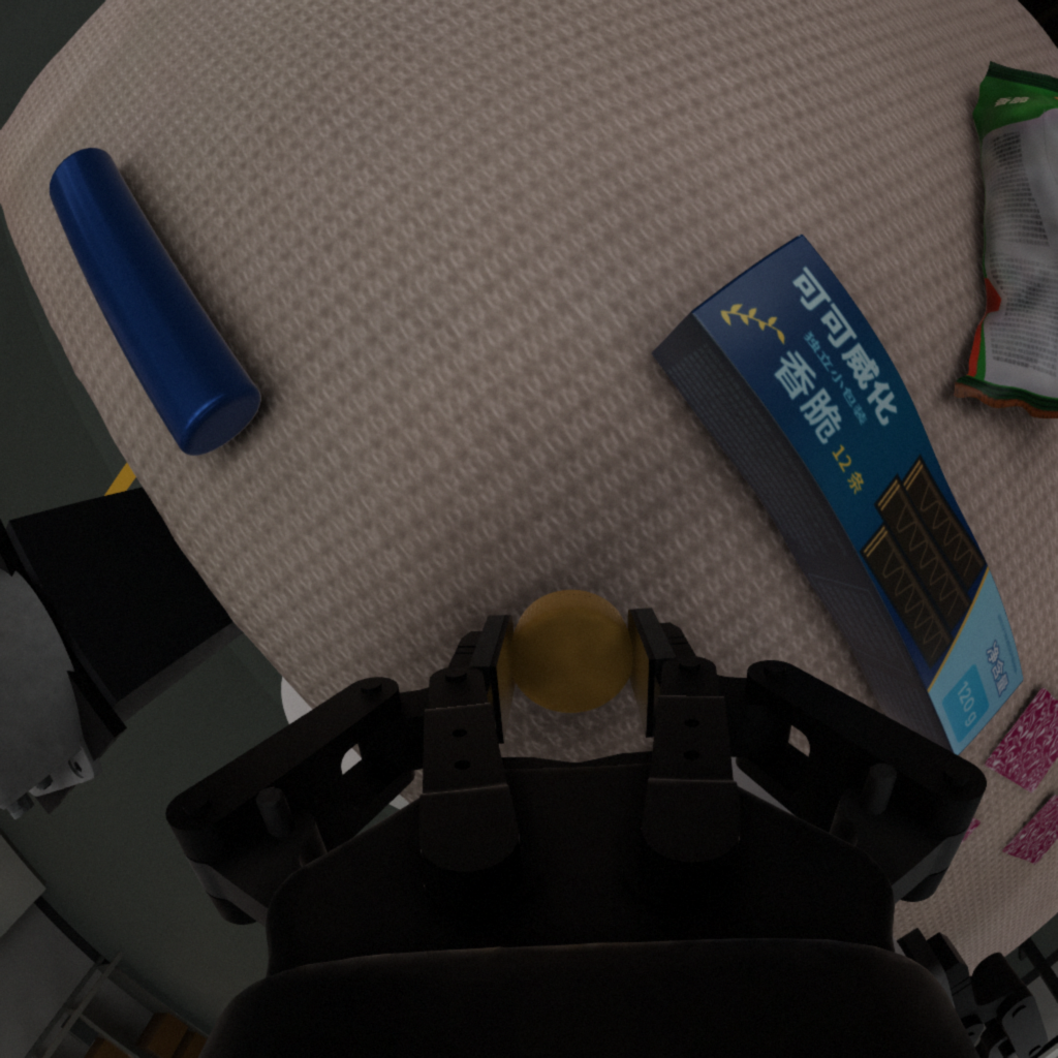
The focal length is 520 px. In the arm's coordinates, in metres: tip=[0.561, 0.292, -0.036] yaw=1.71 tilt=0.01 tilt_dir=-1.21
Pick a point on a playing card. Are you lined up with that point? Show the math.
Playing card: at (1036, 737)
Where the gripper would land: (569, 593)
Offset right in the picture: about 0.295 m
Offset up in the picture: about -0.121 m
Picture right, in the arm's axes = (cos(yaw), sin(yaw)) = (cos(1.71), sin(1.71)) = (-0.139, 0.990)
Picture up, in the arm's axes = (-sin(yaw), cos(yaw)) = (-0.990, -0.139)
Move = offset right * picture right + offset up * picture up = 0.295 * (-0.139, 0.990) + (-0.121) * (-0.990, -0.139) = (0.079, 0.309) m
Goal = tip + move = (0.561, 0.292) + (0.079, 0.309) = (0.640, 0.601) m
Distance to move = sqrt(0.079^2 + 0.309^2) = 0.319 m
Lined up (within 0.02 m)? 0.319 >= 0.02, so no
